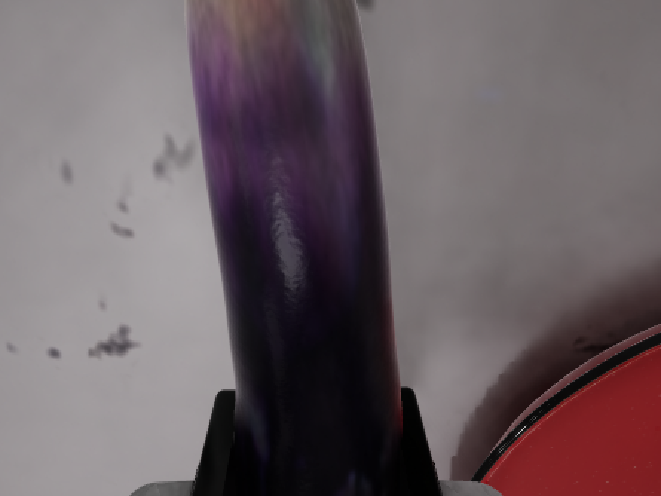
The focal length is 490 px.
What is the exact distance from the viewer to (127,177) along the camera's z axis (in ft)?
0.500

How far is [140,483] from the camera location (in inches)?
8.53

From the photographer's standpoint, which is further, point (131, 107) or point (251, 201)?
point (131, 107)

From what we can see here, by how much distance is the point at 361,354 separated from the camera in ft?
0.279

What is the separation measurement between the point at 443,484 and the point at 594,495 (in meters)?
0.163

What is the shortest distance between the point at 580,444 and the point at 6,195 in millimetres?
235

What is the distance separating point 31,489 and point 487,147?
0.241 m

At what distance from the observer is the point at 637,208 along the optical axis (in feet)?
0.533

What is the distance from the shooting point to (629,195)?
6.31 inches

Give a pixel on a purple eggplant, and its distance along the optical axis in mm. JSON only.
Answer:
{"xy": [293, 103], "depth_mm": 66}

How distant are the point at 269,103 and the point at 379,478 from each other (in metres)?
0.076

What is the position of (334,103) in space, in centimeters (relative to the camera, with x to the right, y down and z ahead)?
(0.1, -2.0, 6.8)

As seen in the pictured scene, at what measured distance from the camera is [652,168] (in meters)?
0.157

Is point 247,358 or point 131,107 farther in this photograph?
point 131,107

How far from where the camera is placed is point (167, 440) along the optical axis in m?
0.205

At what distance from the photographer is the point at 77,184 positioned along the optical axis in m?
0.153

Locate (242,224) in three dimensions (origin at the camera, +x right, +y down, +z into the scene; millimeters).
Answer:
(-13, -3, 74)

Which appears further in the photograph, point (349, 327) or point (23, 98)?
point (23, 98)
